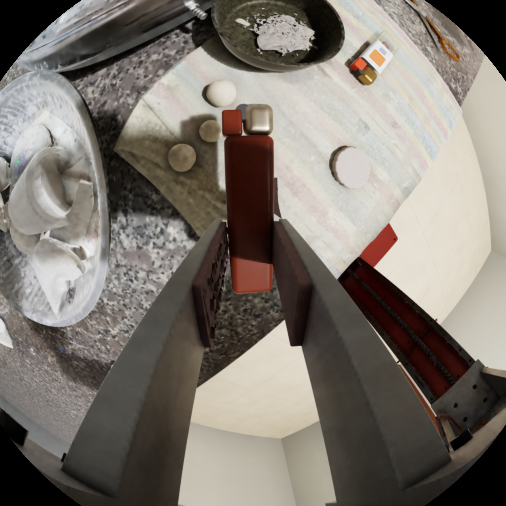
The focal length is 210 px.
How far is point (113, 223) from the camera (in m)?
0.13
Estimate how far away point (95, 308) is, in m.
0.16
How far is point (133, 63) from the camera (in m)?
0.09
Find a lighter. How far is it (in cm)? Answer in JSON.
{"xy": [368, 67], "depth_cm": 9.4}
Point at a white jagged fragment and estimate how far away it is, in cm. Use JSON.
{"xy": [47, 253], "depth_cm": 8.6}
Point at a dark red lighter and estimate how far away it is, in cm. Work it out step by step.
Pixel: (242, 176)
Edges: (226, 199), (273, 197)
Size in pixels = sqrt((273 - 226)**2 + (199 - 197)**2) = 47 px
Physical size ~ 1.9 cm
Depth = focal length * physical size / size in pixels = 210 * 1.9 / 47 = 8.5 cm
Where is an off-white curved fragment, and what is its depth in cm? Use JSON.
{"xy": [77, 235], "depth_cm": 10.1}
